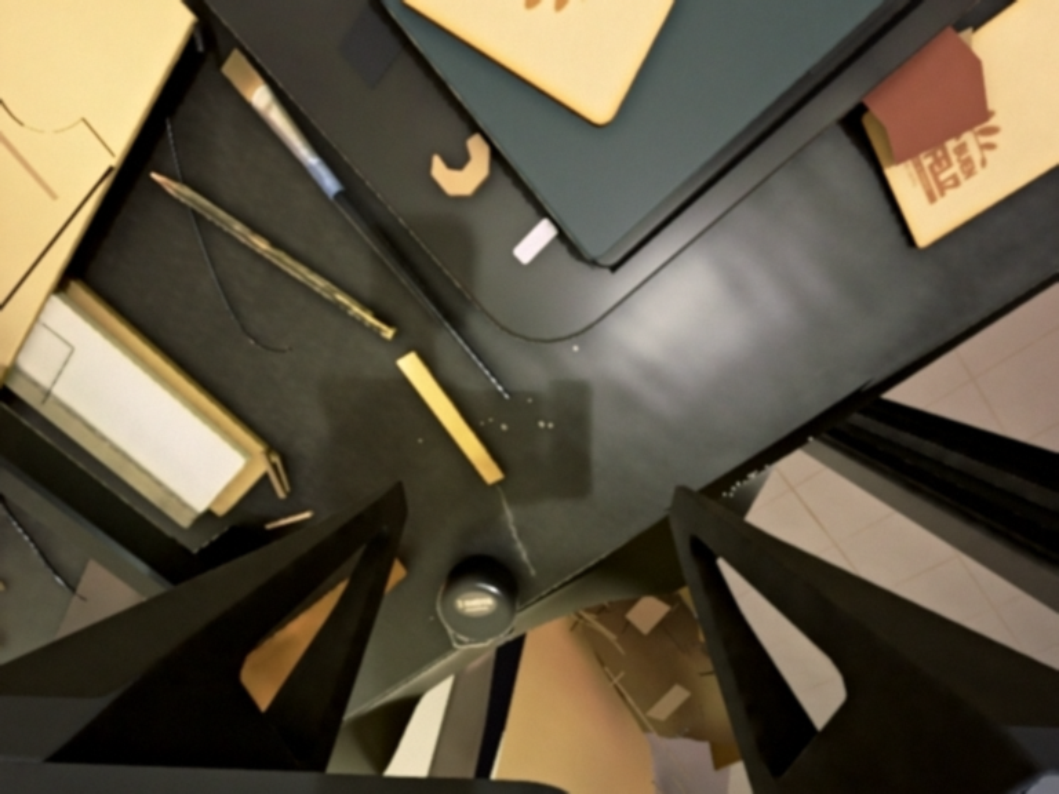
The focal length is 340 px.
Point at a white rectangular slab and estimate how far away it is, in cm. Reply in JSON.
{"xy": [90, 410], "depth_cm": 19.7}
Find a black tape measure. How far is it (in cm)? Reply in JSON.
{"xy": [479, 597], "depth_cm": 20.2}
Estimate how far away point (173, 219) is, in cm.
17.4
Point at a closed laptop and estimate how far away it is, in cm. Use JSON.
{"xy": [716, 110], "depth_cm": 11.7}
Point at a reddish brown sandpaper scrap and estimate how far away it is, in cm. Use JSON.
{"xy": [956, 79], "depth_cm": 12.3}
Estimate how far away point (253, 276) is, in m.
0.179
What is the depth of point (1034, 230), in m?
0.148
